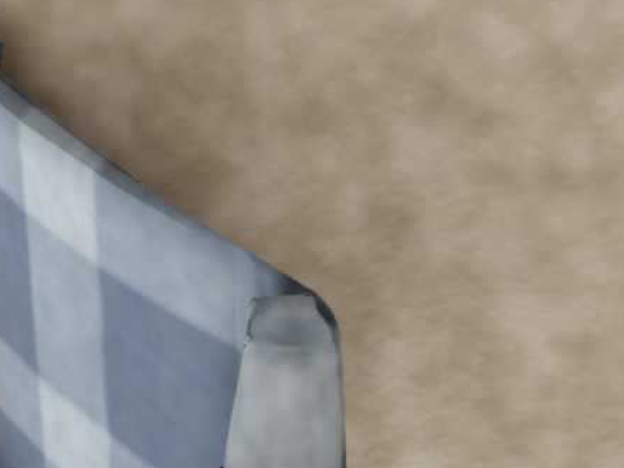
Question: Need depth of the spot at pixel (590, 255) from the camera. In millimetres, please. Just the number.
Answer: 284

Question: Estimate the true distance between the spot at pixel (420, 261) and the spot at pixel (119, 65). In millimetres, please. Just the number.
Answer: 49

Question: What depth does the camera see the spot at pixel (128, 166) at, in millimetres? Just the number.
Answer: 290

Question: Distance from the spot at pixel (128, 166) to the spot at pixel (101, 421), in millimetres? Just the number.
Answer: 40

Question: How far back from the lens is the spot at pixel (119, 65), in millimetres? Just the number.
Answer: 284

